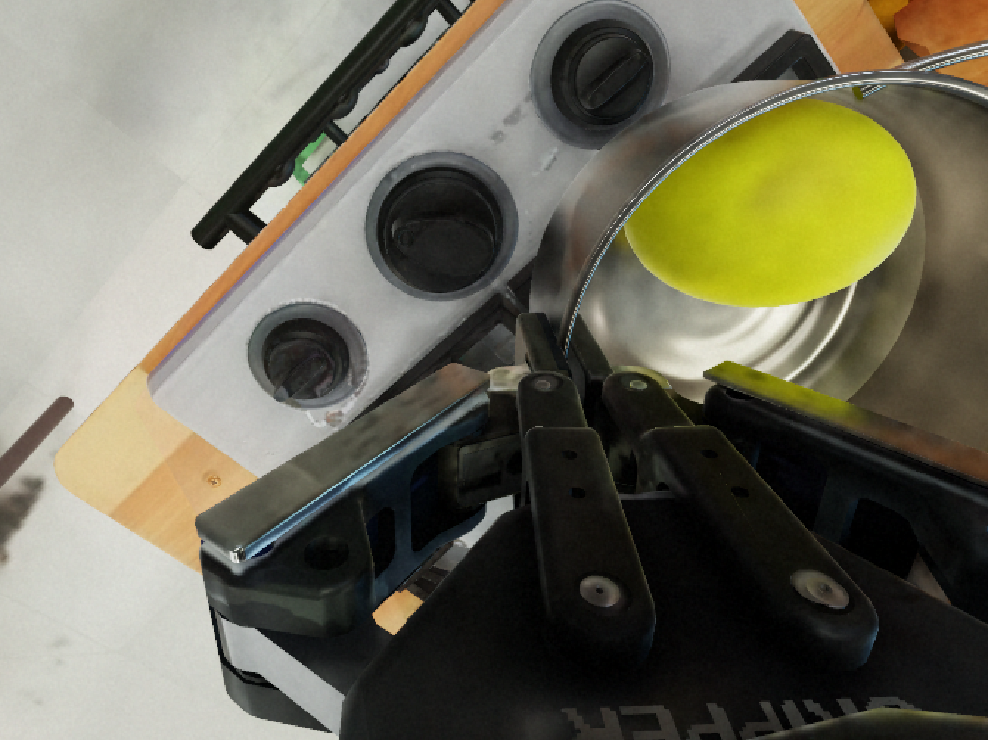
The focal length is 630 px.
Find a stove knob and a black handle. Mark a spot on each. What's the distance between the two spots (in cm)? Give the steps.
Stove knob: at (437, 213), depth ≈ 23.1 cm
Black handle: at (310, 120), depth ≈ 30.1 cm
Difference in the image plane ≈ 8.2 cm
Depth difference = 30.1 - 23.1 = 7.0 cm
Distance = sqrt(difference in the image plane^2 + depth difference^2) = sqrt(8.2^2 + 7.0^2) = 10.8 cm
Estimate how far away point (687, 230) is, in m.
0.152
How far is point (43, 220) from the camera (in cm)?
82.9
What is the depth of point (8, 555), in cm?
105.2
